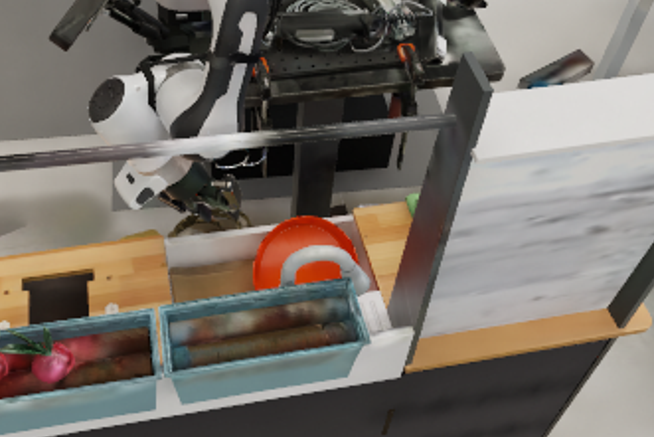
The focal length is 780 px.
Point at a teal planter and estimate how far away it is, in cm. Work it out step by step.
Location: (194, 337)
Edge pixels: (162, 357), (365, 323)
Apparent size = √((365 − 162)² + (357 − 323)²) = 206 px
True size ≈ 26.5 cm
Depth = focal length × true size / apparent size = 780 × 26.5 / 206 = 100.3 cm
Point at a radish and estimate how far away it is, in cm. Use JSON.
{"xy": [46, 360], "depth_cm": 96.2}
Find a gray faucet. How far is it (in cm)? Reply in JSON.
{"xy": [315, 254], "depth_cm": 101.7}
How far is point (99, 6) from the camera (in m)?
1.13
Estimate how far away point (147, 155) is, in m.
0.78
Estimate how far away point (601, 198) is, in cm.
95.9
